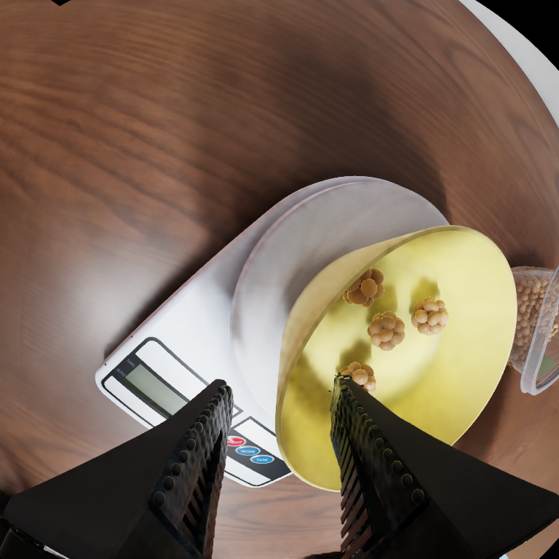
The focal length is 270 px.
Report the depth value at the point at (453,381). (in centimetres) Roughly is fine.
12
Which is closer to the camera if you compare the point at (287,426) and the point at (389,263)?
point at (287,426)
please estimate depth for the point at (350,276)
(in centimetres) Roughly is fine.
7
Work out how far the point at (233,153) is from the camera's viewpoint. (in centimetres) Roughly is fine.
13
what depth is the point at (357,187) at
(in centimetres) Roughly is fine.
11
Measure the straight-line distance from the point at (350,276) to the point at (357,187). (in centimetres) Roughly is fine.
6
